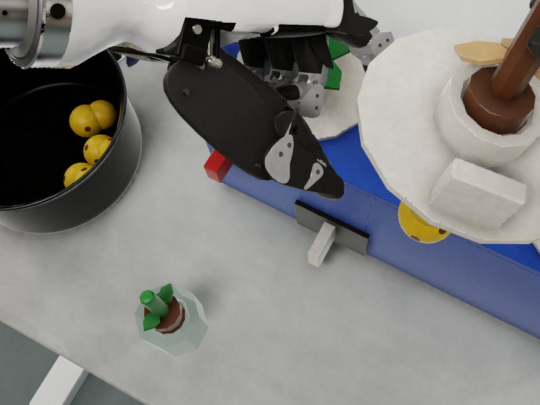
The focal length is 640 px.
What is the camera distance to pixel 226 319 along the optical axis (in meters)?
0.525

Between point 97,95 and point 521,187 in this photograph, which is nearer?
point 521,187

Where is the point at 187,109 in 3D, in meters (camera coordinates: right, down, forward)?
(-0.033, -0.037, 0.251)

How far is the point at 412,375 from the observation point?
497 millimetres

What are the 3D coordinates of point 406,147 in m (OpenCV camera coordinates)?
(0.054, -0.022, 0.250)

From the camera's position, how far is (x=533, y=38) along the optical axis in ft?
0.650

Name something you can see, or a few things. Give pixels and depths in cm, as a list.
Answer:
- seedling [161,316]: 46.5 cm

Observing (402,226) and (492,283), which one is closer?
(402,226)

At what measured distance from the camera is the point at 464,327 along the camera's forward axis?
507 mm

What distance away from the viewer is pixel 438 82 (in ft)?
0.880

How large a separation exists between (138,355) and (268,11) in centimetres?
34.5

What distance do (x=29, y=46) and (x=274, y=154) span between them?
10.6 centimetres

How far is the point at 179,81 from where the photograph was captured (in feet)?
0.816

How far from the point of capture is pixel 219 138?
26.2cm

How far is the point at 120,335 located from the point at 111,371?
0.028 metres

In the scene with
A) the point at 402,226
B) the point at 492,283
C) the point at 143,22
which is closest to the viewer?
the point at 143,22

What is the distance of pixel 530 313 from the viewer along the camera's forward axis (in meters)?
0.458

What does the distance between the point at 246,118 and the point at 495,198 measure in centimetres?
10.8
